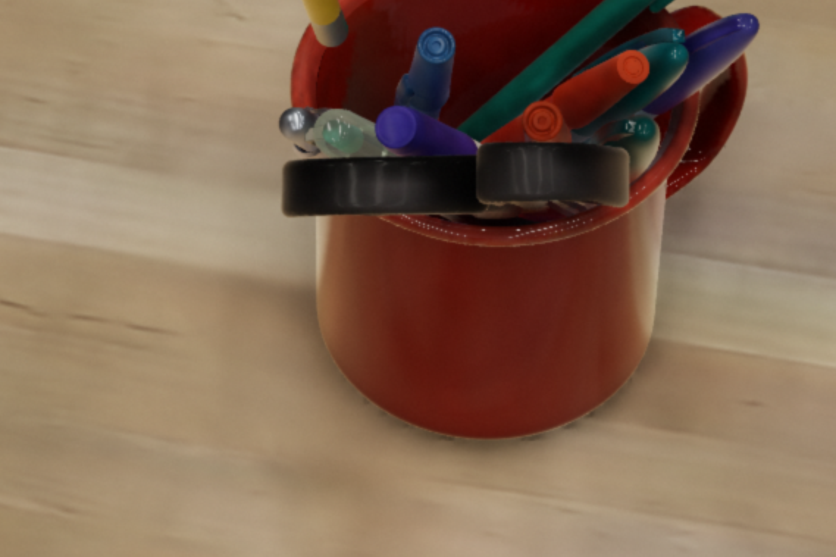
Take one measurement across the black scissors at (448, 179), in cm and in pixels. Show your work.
True size: about 7.0 cm
Opposite edges: (282, 176), (628, 184)
Size in pixels = sqrt((628 - 282)^2 + (184 - 176)^2) = 346 px
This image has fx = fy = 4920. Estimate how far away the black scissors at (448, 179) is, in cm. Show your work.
Depth = focal length * true size / size in pixels = 4920 * 7.0 / 346 = 99.5 cm
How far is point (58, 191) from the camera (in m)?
1.180
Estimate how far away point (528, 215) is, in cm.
110.9
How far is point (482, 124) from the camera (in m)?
1.140
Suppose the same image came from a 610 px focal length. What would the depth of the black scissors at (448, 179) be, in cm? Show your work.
Depth = focal length * true size / size in pixels = 610 * 7.0 / 346 = 12.3 cm
